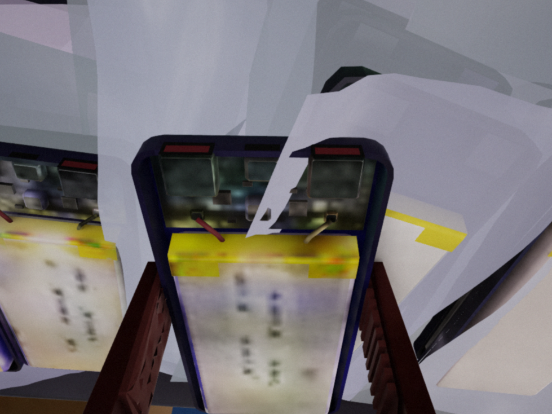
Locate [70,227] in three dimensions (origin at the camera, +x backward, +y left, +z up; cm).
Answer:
(-14.9, 7.8, -0.8)

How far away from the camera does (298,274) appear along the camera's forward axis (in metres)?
0.115

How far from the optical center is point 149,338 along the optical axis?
0.376 feet

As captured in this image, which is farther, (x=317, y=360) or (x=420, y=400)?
(x=317, y=360)

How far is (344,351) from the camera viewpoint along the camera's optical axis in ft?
0.513

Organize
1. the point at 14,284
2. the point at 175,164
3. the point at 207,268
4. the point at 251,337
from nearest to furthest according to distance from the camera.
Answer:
the point at 175,164 → the point at 207,268 → the point at 251,337 → the point at 14,284

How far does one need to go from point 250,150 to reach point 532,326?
14.0cm

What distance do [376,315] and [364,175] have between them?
0.138ft

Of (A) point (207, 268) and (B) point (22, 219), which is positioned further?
(B) point (22, 219)

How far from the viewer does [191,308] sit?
0.126 m

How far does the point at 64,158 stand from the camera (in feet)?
0.428

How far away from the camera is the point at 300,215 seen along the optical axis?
111 mm

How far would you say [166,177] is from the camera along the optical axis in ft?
0.314

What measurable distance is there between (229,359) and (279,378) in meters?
0.023

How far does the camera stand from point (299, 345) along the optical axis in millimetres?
138

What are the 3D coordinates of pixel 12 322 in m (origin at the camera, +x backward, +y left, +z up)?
(-0.180, 0.120, -0.052)

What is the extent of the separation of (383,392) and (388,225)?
4.7cm
